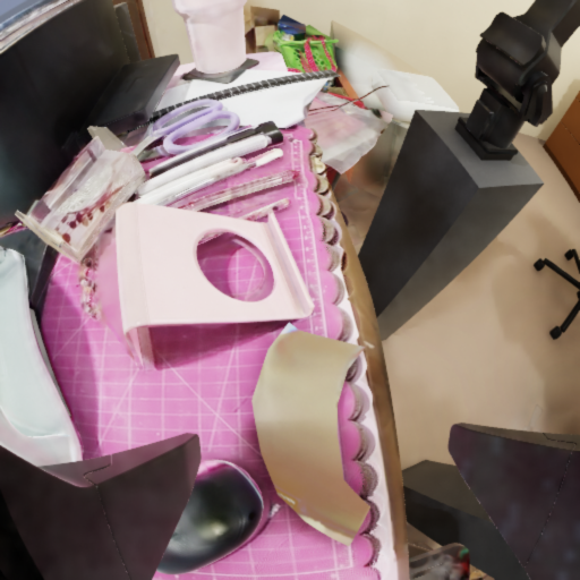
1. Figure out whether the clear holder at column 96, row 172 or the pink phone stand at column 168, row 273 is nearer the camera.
Going with the pink phone stand.
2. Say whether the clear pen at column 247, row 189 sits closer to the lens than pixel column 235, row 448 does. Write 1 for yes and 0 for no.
0
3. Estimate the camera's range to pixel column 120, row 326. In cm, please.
I'd say 18.9 cm.
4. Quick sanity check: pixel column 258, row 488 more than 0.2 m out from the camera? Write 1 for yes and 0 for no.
0
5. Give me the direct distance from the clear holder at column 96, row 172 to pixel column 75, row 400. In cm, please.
About 18.1 cm apart.
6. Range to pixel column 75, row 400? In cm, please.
Around 16.5 cm.
